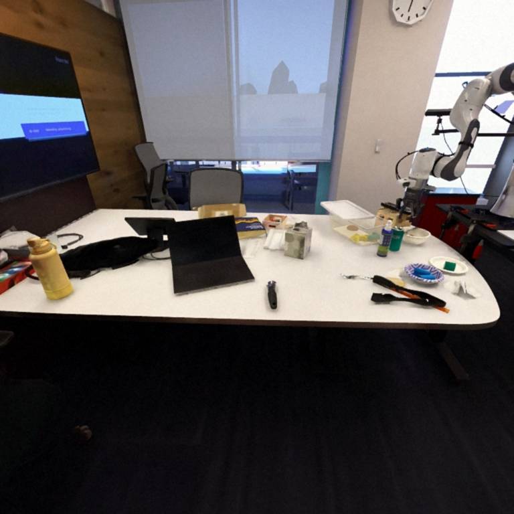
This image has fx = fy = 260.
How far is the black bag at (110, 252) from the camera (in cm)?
127.4
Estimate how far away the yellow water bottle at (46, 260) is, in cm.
101.3
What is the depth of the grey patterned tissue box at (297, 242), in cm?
132.2
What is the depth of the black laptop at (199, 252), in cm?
126.3
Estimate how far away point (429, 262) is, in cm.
129.5
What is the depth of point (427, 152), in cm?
121.4
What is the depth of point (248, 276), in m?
1.182
